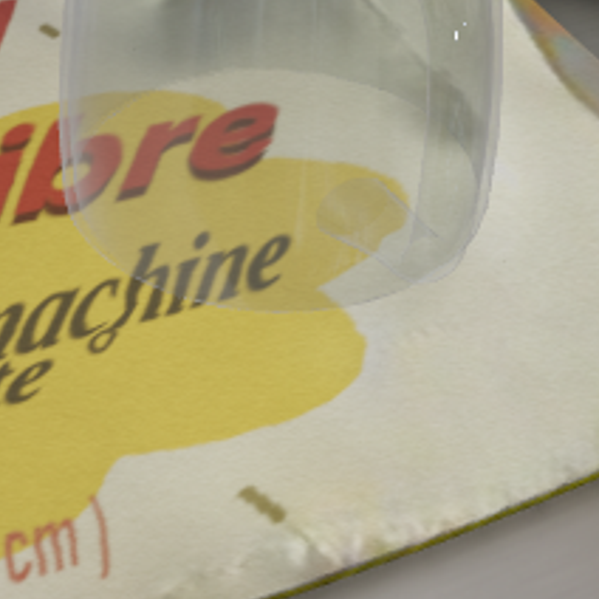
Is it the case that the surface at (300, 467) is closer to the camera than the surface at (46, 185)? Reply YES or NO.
YES
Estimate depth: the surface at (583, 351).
Roughly 466mm
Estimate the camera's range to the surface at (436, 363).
Roughly 459mm
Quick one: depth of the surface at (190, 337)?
Roughly 463mm
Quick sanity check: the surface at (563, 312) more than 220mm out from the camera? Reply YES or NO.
YES
